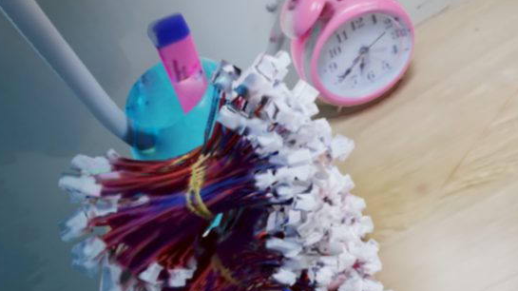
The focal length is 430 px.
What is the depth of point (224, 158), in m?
0.205
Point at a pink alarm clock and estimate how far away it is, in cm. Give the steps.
Position in the image: (359, 17)
Edge pixels: (291, 38), (408, 16)
Apparent span = sqrt((408 - 291)^2 + (38 - 16)^2) = 119 px
Physical span ≈ 8.2 cm
Distance = focal length * physical span / apparent span = 430 * 8.2 / 119 = 29.6 cm
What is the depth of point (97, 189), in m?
0.202
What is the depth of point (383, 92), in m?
0.338
